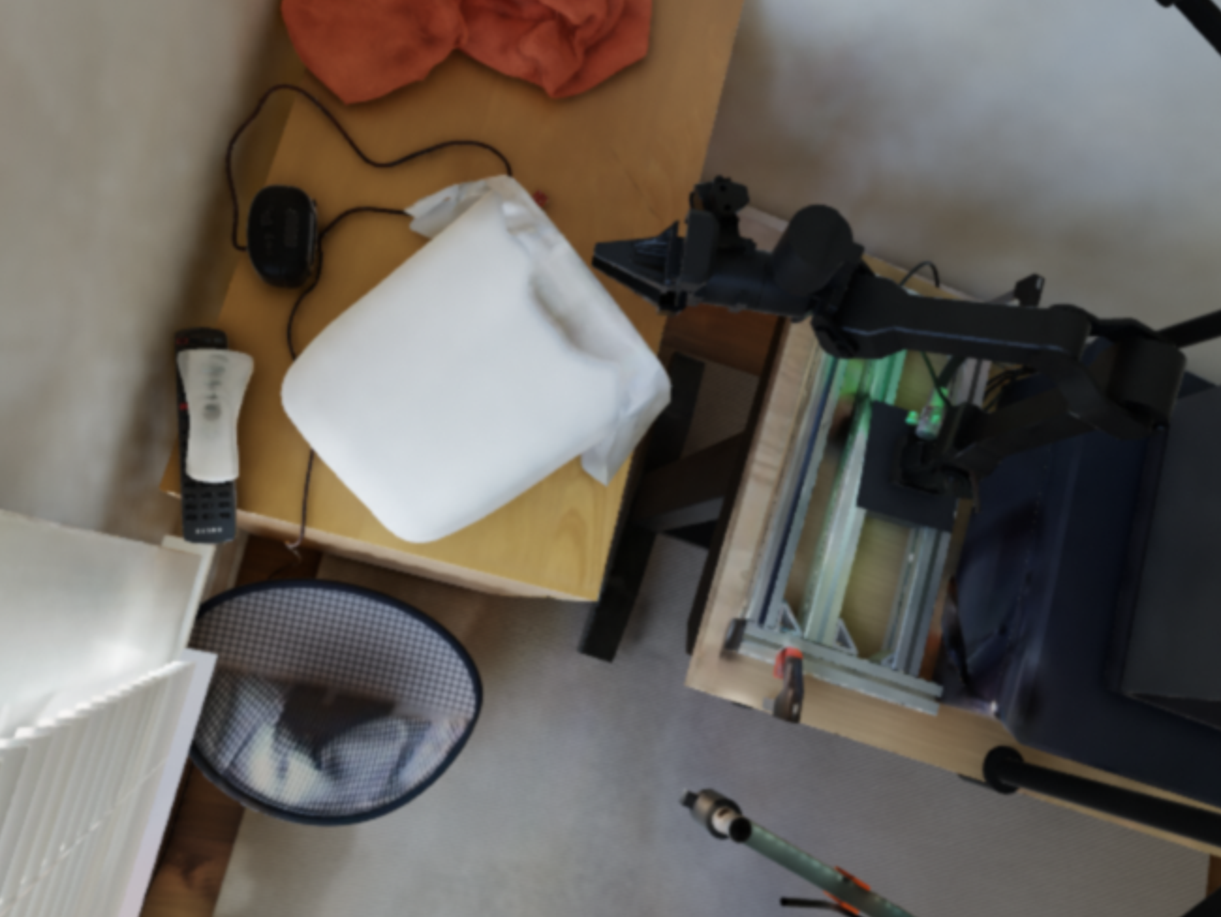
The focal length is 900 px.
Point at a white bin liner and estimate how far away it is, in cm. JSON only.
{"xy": [570, 309], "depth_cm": 82.1}
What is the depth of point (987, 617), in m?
1.083
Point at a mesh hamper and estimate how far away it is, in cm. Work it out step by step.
Location: (348, 681)
Edge pixels: (334, 580), (334, 826)
Size in the image = 826 - 580 = 246 px
Actual size ~ 34.0 cm
Distance from the camera = focal length * actual size / size in the image = 900 * 34.0 / 246 = 124.4 cm
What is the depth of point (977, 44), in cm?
123.2
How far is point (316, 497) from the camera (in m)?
0.930
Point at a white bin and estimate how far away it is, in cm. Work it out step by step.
Location: (438, 378)
Edge pixels: (324, 463), (542, 318)
Size in the image = sqrt((542 - 324)**2 + (463 - 318)**2) = 262 px
Actual size ~ 23.7 cm
Distance from the camera = focal length * actual size / size in the image = 900 * 23.7 / 262 = 81.4 cm
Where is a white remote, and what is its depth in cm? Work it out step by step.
Location: (211, 425)
Edge pixels: (216, 349), (216, 482)
Size in the image = 482 - 349 = 133 px
Actual size ~ 13.0 cm
Distance from the camera = focal length * actual size / size in the image = 900 * 13.0 / 133 = 88.0 cm
